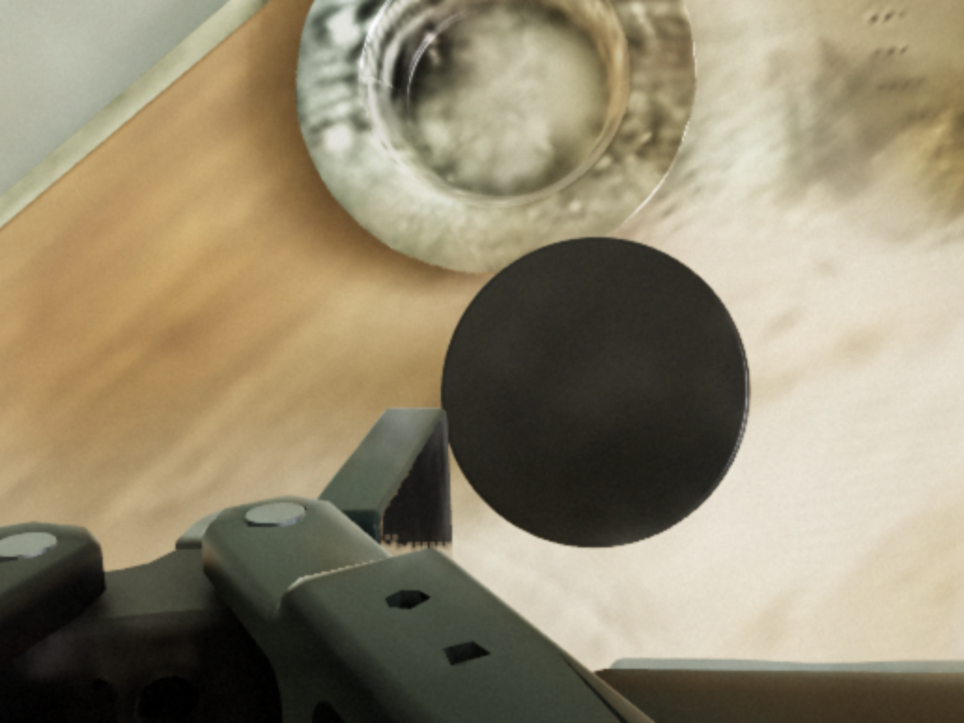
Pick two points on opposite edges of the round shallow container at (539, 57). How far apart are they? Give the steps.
Physical size ~ 9.6 cm
Edge pixels: (302, 137), (687, 9)
Apparent size = sqrt((687 - 302)**2 + (137 - 9)**2) = 406 px
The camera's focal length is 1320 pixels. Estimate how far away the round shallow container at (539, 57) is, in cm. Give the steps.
Distance = focal length * physical size / apparent size = 1320 * 9.6 / 406 = 31.2 cm
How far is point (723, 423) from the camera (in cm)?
21.2
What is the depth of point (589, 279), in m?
0.22
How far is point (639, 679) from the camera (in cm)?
8.9
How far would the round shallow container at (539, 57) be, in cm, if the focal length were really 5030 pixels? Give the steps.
Distance = focal length * physical size / apparent size = 5030 * 9.6 / 406 = 118.9 cm
